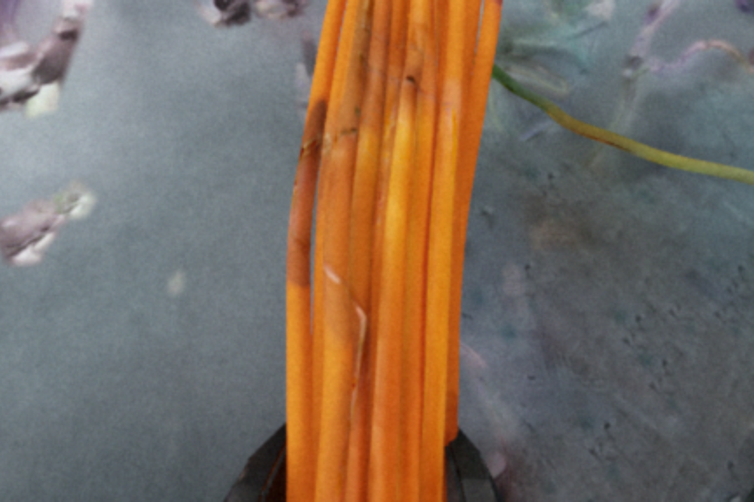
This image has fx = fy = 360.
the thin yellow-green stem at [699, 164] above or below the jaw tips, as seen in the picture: above
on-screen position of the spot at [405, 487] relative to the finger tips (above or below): below
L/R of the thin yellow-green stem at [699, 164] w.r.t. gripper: right
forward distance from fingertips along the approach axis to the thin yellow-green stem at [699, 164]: 110 millimeters
